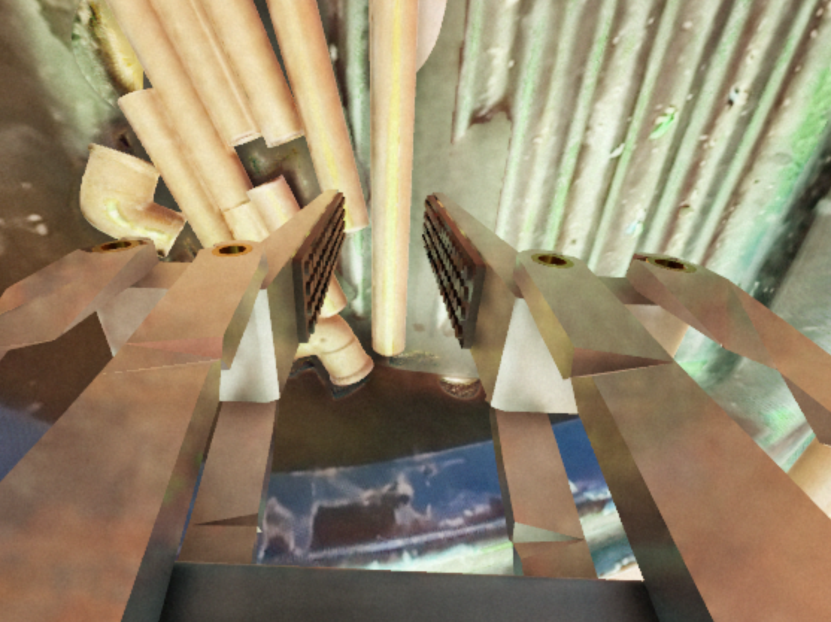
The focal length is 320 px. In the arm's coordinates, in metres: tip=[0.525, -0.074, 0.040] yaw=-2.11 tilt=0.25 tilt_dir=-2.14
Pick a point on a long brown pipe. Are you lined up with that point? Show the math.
Long brown pipe: pixel (390, 24)
Where the gripper would land: (363, 196)
Offset right in the picture ≈ 0.005 m
Offset up in the picture ≈ 0.070 m
Picture right, in the arm's axes = (cos(yaw), sin(yaw)) = (cos(-2.11), sin(-2.11)) = (-0.513, -0.858)
Picture up, in the arm's axes = (-sin(yaw), cos(yaw)) = (0.858, -0.513)
Move = offset right * picture right + offset up * picture up = 0.005 * (-0.513, -0.858) + 0.070 * (0.858, -0.513) = (0.057, -0.040) m
New position = tip + move = (0.525, -0.074) + (0.057, -0.040) = (0.582, -0.114) m
Length of the move = sqrt(0.057^2 + (-0.040)^2) = 0.070 m
Lined up (within 0.02 m)? 0.070 >= 0.02, so no
